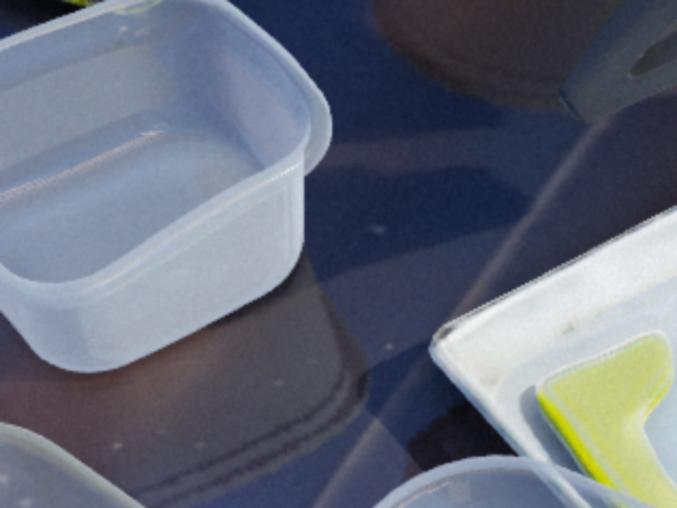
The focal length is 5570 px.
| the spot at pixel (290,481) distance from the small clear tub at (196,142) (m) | 0.12 |
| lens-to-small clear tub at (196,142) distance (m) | 1.38 |
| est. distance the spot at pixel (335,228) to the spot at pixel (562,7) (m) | 0.09 |
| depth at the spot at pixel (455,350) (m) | 1.29 |
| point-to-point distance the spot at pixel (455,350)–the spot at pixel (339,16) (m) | 0.14 |
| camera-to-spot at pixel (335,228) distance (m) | 1.35 |
